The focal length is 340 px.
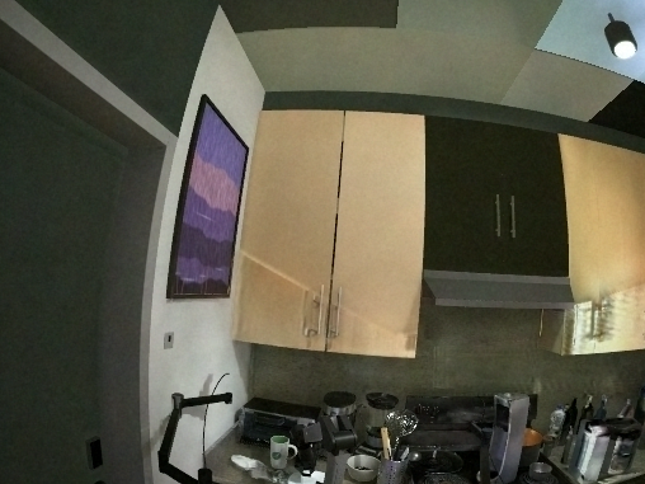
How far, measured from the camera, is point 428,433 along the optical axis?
4.962 ft

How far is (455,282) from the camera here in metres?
1.402

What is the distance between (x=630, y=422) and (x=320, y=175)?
2.031 m

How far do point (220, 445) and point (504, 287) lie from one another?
1.481 m

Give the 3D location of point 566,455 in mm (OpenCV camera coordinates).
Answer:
(1252, 1096, 1168)

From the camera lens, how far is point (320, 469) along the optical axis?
1.334 m

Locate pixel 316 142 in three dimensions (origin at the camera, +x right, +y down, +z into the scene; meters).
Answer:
(-0.028, -0.484, 1.606)

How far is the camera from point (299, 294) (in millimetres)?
1516

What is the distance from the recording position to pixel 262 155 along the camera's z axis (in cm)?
163.1

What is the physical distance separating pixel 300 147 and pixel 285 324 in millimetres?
846

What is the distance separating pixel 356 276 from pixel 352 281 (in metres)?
0.028

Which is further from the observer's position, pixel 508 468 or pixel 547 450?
pixel 547 450

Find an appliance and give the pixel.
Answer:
(621, 454)

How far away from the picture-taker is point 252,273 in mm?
1554

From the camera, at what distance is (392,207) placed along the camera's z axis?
59.83 inches

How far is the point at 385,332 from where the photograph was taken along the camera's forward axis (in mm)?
1447

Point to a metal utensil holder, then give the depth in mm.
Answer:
(404,465), 1143 mm

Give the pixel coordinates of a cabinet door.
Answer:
[362, 254]

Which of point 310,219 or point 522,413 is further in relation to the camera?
point 310,219
